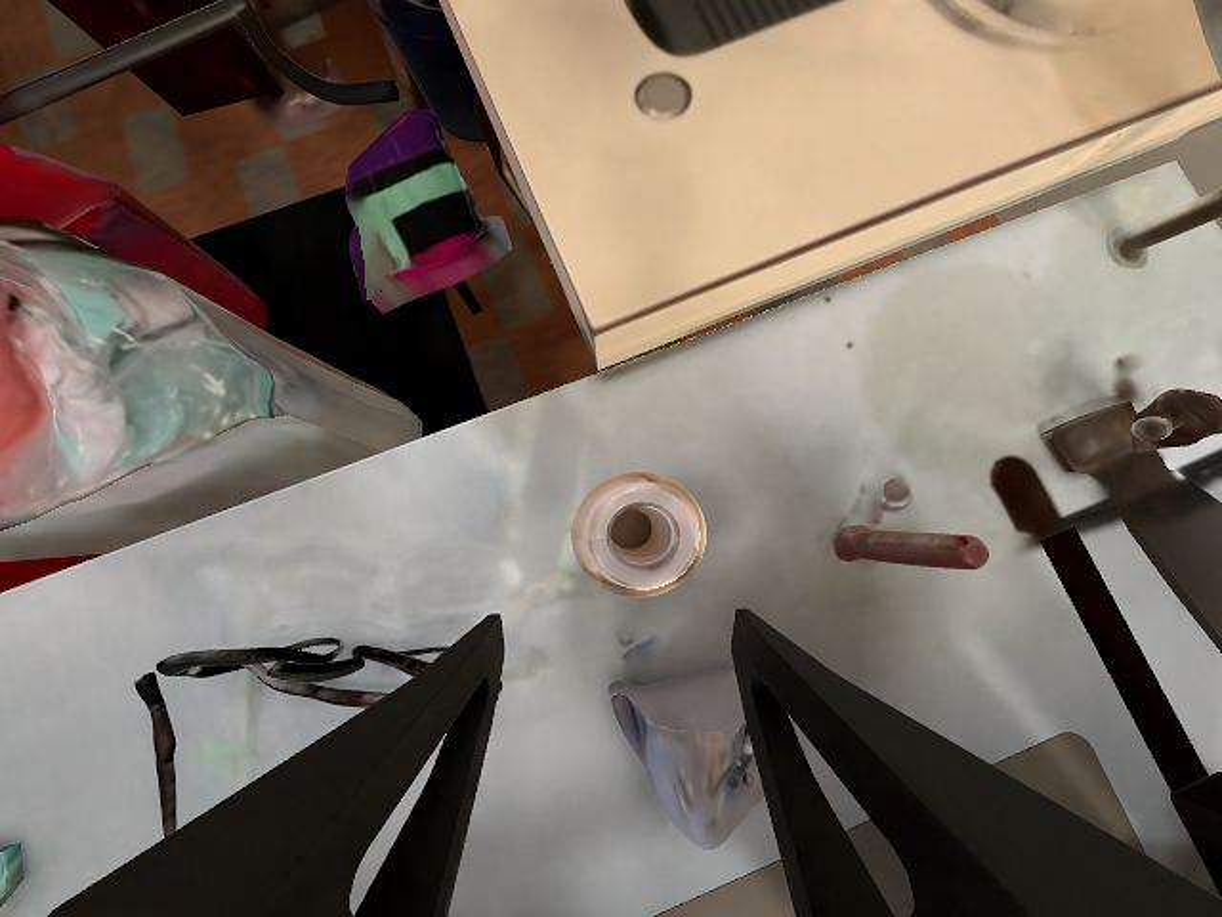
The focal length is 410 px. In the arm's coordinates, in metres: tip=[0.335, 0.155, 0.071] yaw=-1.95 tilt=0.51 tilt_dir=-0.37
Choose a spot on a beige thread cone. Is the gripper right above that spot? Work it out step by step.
Beige thread cone: pixel (634, 535)
Spot straight below the gripper: (613, 574)
Offset right in the picture ≈ 0.007 m
Offset up in the picture ≈ 0.022 m
Picture right, in the arm's axes = (cos(yaw), sin(yaw)) = (cos(-1.95), sin(-1.95)) = (-0.370, -0.929)
Picture up, in the arm's axes = (-sin(yaw), cos(yaw)) = (0.929, -0.370)
Move = offset right * picture right + offset up * picture up = 0.007 * (-0.370, -0.929) + 0.022 * (0.929, -0.370) = (0.018, -0.015) m
New position = tip + move = (0.335, 0.155) + (0.018, -0.015) = (0.353, 0.140) m
Distance to move = sqrt(0.018^2 + (-0.015)^2) = 0.023 m
Lined up (within 0.02 m)? 0.023 >= 0.02, so no
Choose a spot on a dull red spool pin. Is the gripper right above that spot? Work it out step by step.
Dull red spool pin: pixel (946, 553)
Spot straight below the gripper: (613, 574)
Offset right in the picture ≈ 0.120 m
Offset up in the picture ≈ 0.017 m
Picture right, in the arm's axes = (cos(yaw), sin(yaw)) = (cos(-1.95), sin(-1.95)) = (-0.370, -0.929)
Picture up, in the arm's axes = (-sin(yaw), cos(yaw)) = (0.929, -0.370)
Move = offset right * picture right + offset up * picture up = 0.120 * (-0.370, -0.929) + 0.017 * (0.929, -0.370) = (-0.029, -0.118) m
New position = tip + move = (0.335, 0.155) + (-0.029, -0.118) = (0.306, 0.037) m
Distance to move = sqrt((-0.029)^2 + (-0.118)^2) = 0.122 m
Lined up (within 0.02 m)? 0.122 >= 0.02, so no
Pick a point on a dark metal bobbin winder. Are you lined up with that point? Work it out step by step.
Dark metal bobbin winder: pixel (1182, 545)
Spot straight below the gripper: (613, 574)
Offset right in the picture ≈ 0.290 m
Offset up in the picture ≈ 0.017 m
Picture right, in the arm's axes = (cos(yaw), sin(yaw)) = (cos(-1.95), sin(-1.95)) = (-0.370, -0.929)
Picture up, in the arm's axes = (-sin(yaw), cos(yaw)) = (0.929, -0.370)
Move = offset right * picture right + offset up * picture up = 0.290 * (-0.370, -0.929) + 0.017 * (0.929, -0.370) = (-0.092, -0.276) m
New position = tip + move = (0.335, 0.155) + (-0.092, -0.276) = (0.243, -0.121) m
Distance to move = sqrt((-0.092)^2 + (-0.276)^2) = 0.291 m
Lined up (within 0.02 m)? 0.291 >= 0.02, so no
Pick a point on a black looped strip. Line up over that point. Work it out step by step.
Black looped strip: pixel (304, 663)
Spot straight below the gripper: (613, 574)
Offset right in the picture ≈ -0.126 m
Offset up in the picture ≈ -0.031 m
Picture right, in the arm's axes = (cos(yaw), sin(yaw)) = (cos(-1.95), sin(-1.95)) = (-0.370, -0.929)
Picture up, in the arm's axes = (-sin(yaw), cos(yaw)) = (0.929, -0.370)
Move = offset right * picture right + offset up * picture up = -0.126 * (-0.370, -0.929) + (-0.031) * (0.929, -0.370) = (0.018, 0.129) m
New position = tip + move = (0.335, 0.155) + (0.018, 0.129) = (0.353, 0.284) m
Distance to move = sqrt(0.018^2 + 0.129^2) = 0.130 m
Lined up before the move (within 0.02 m)? 0.130 >= 0.02, so no
